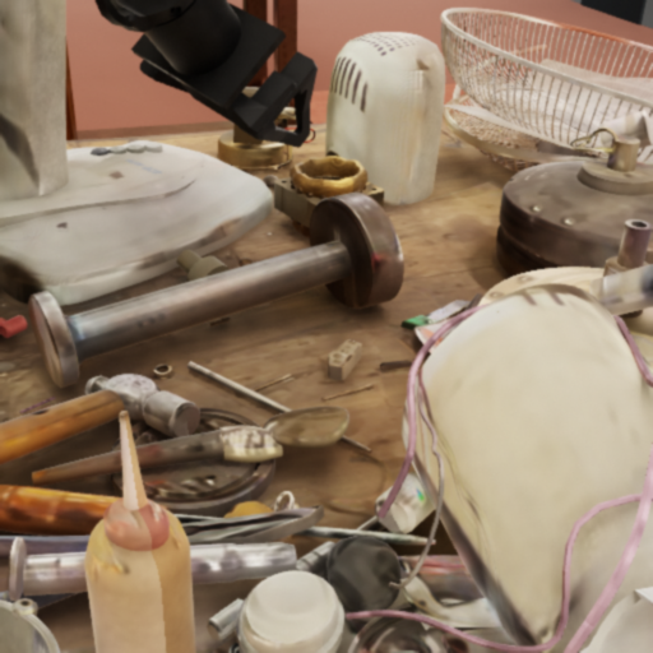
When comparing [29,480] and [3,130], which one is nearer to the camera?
[29,480]

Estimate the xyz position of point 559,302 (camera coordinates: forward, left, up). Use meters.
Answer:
(0.408, -0.108, 0.011)

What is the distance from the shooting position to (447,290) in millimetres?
685

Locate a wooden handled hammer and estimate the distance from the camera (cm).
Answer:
(171, 408), 47.7 cm

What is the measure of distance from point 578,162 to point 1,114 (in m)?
0.47

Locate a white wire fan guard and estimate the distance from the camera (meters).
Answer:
(517, 96), 0.970 meters

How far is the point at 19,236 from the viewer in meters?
0.67

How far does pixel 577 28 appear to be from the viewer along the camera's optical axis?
3.533ft

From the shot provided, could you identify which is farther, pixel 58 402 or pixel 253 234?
pixel 253 234

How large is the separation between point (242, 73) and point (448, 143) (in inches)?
17.81

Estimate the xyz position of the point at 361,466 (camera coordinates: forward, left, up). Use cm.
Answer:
(49.6, -2.0, -7.9)

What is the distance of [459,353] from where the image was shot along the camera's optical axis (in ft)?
1.34

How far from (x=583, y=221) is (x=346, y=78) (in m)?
0.26

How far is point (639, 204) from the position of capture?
2.150 ft

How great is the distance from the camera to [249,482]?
0.46m

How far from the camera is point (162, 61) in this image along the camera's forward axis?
61.8cm

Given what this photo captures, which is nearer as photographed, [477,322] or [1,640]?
[1,640]

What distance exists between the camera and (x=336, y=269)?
0.62 metres

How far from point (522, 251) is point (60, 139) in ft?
1.23

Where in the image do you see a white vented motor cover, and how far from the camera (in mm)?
(389, 89), 771 mm

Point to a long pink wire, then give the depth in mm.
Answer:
[617,574], 263 mm
